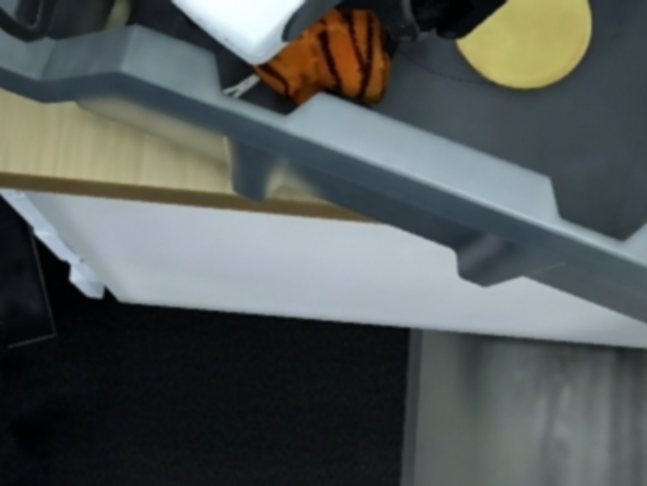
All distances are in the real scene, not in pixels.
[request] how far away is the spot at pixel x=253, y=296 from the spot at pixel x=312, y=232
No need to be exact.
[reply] That's roughly 40 cm.
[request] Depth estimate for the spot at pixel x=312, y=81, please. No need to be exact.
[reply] I'd say 47 cm.
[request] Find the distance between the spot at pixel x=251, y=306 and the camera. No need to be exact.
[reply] About 121 cm.
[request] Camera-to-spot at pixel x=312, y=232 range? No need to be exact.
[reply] Around 73 cm.
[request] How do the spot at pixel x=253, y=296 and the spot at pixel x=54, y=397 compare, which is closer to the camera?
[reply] The spot at pixel x=253, y=296, I think.
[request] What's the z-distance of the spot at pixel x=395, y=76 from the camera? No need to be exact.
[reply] Roughly 51 cm.
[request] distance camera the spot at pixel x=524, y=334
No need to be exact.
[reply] I'd estimate 128 cm.
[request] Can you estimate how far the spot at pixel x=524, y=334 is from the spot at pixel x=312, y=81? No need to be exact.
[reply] 88 cm or so.
